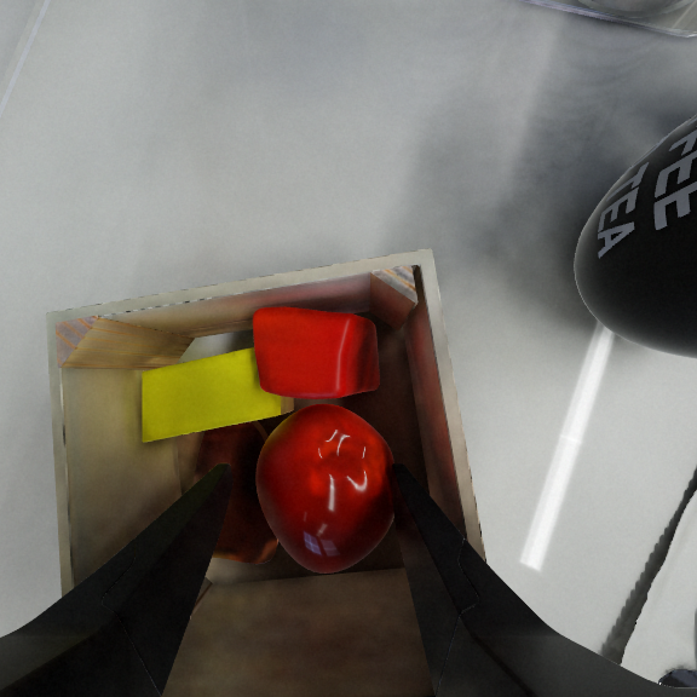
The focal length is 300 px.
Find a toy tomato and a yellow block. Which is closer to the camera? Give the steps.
Toy tomato: at (330, 478), depth ≈ 9.9 cm
Yellow block: at (224, 401), depth ≈ 12.6 cm
Compare the depths: 9.9 < 12.6
Answer: toy tomato
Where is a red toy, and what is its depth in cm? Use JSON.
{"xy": [334, 359], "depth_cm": 11.3}
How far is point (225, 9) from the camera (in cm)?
18.0
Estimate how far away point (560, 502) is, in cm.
14.3
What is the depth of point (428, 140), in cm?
16.3
